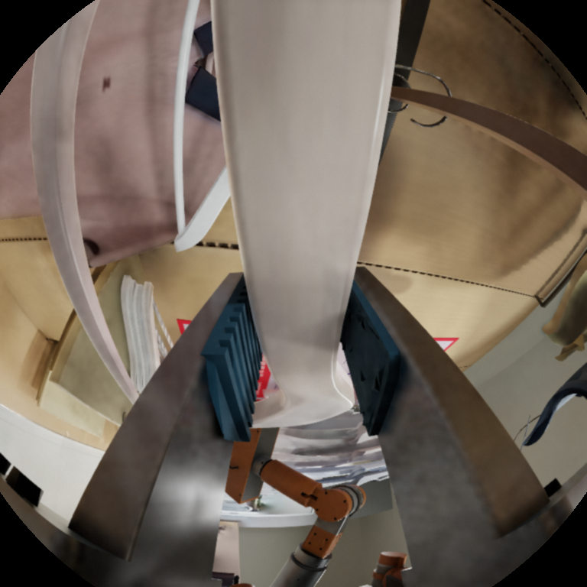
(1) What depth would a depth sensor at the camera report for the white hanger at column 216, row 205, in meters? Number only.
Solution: 0.226
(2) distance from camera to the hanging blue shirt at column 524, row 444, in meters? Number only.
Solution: 0.120
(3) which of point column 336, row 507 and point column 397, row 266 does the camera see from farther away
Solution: point column 397, row 266
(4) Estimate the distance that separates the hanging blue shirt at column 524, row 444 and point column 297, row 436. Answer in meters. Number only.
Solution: 0.865
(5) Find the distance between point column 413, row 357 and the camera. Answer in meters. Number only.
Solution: 0.031
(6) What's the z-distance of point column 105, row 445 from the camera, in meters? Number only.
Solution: 1.114
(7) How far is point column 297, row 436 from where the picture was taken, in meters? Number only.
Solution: 0.850
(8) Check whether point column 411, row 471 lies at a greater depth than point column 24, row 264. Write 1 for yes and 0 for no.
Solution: 0
